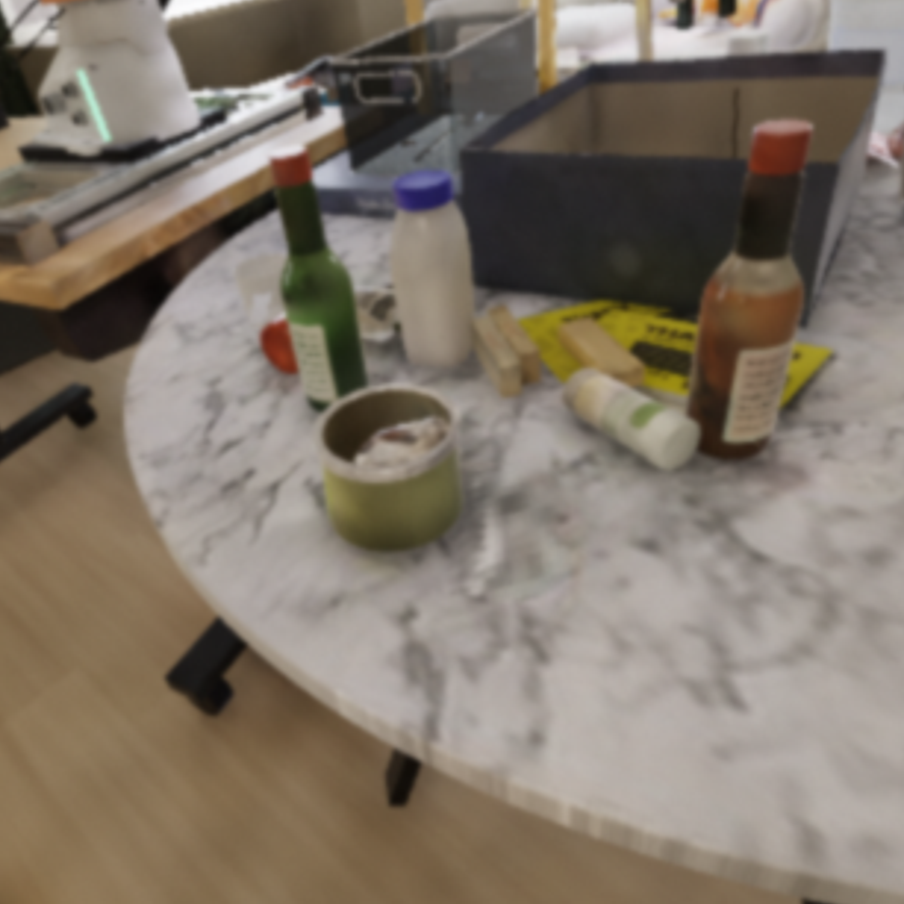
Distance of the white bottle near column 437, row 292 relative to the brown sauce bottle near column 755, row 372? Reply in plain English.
roughly 21 centimeters
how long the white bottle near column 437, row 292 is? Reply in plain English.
It's about 12 centimeters long.
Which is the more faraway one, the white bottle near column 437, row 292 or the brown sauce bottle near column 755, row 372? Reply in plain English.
The white bottle sits farther back.
